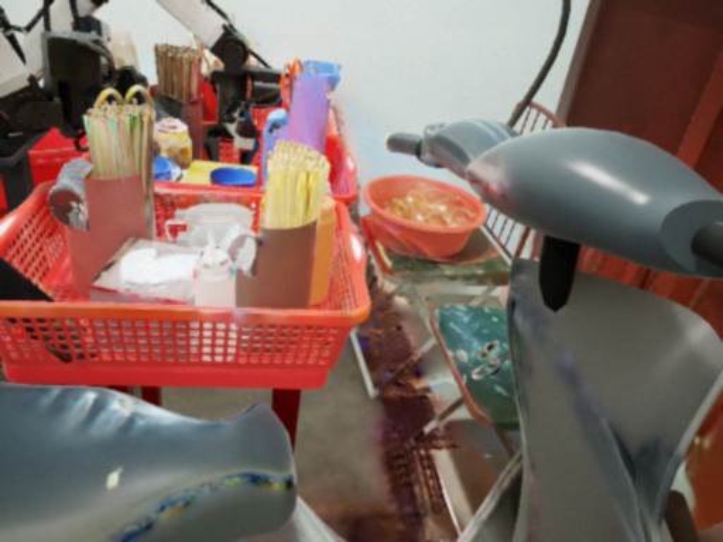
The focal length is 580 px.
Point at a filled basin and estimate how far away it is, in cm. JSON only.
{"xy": [452, 215], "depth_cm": 164.8}
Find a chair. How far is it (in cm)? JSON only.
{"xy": [473, 257], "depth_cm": 160.0}
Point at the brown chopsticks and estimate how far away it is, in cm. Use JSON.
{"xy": [184, 62], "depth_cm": 104.8}
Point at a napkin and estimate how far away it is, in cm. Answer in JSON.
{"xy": [139, 273], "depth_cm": 71.7}
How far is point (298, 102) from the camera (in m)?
1.03
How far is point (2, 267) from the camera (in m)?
0.69
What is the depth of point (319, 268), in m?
0.86
